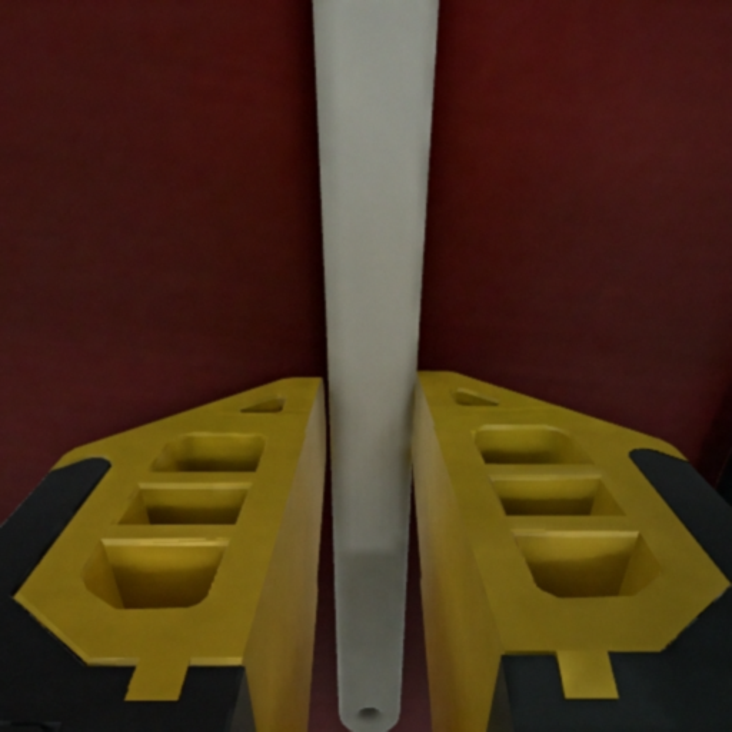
viewer distance to the spot at (728, 411): 0.139m
the spot at (491, 501) distance from lens: 0.080m
depth reading for the spot at (625, 446): 0.091m
the spot at (70, 422) z distance from camera: 0.140m
the spot at (391, 55) to the spot at (70, 422) straight line: 0.085m
depth to the spot at (391, 55): 0.085m
Distance (the spot at (625, 446), the spot at (107, 233)): 0.074m
